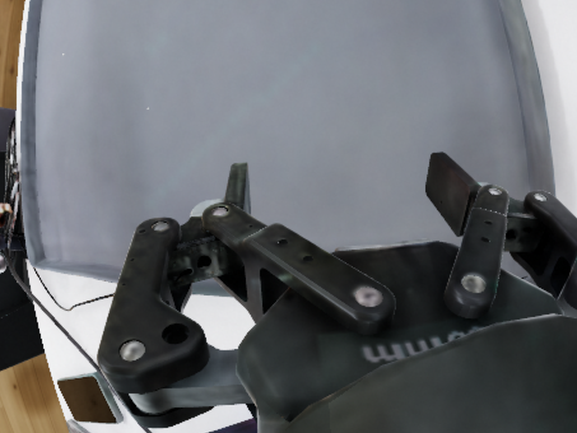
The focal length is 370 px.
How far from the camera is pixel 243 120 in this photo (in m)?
0.29

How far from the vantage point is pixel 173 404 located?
7.5 cm

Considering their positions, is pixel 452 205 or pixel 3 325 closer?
pixel 452 205

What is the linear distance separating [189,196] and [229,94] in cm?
9.8

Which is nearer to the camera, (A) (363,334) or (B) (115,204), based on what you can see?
(A) (363,334)

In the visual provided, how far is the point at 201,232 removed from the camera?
11.5cm

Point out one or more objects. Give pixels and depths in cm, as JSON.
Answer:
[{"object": "phone", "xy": [94, 404], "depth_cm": 44.7}]

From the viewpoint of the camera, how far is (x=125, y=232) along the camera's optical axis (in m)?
0.37

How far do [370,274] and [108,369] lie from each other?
6.5cm

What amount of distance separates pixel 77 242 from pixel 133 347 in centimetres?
42.7

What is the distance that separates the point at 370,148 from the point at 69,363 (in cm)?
54.9

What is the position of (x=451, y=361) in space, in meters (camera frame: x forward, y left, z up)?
(0.041, -0.020, -0.018)

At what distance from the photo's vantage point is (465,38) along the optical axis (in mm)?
208

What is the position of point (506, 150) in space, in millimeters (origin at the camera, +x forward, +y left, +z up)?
(208, -140, 39)

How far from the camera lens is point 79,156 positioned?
15.81 inches

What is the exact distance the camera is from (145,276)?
8.8 centimetres

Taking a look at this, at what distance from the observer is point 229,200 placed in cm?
12.5
